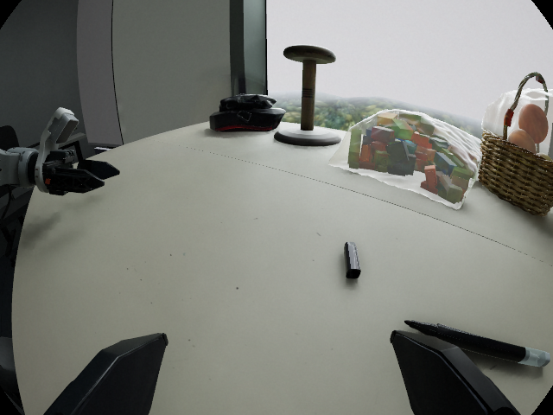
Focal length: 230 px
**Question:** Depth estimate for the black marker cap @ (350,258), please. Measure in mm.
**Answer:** About 163 millimeters.

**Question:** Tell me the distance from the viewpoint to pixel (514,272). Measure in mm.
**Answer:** About 133 millimeters.

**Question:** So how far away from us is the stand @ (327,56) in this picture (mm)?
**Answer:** About 401 millimeters.

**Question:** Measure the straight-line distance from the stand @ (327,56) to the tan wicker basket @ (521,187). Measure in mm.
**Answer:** About 463 millimeters.

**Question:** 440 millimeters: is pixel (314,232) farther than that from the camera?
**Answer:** Nope.

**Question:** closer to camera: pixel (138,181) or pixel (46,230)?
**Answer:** Pixel (46,230).

